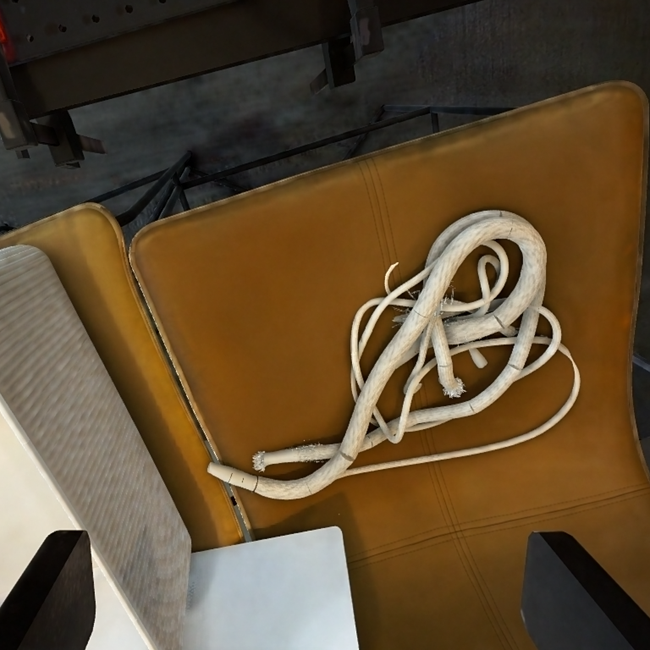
For the fingertips to be even with the white rope at pixel <448, 411>, the arm must advance 0.37 m.
To be in line with the long white cord at pixel <554, 344>, the fingertips should slide 0.26 m to the right.
Distance from the fingertips to point <305, 428>: 0.40 m.
The side-to-side move that centers the gripper on the white rope at pixel <448, 411> is 0.17 m to the right.
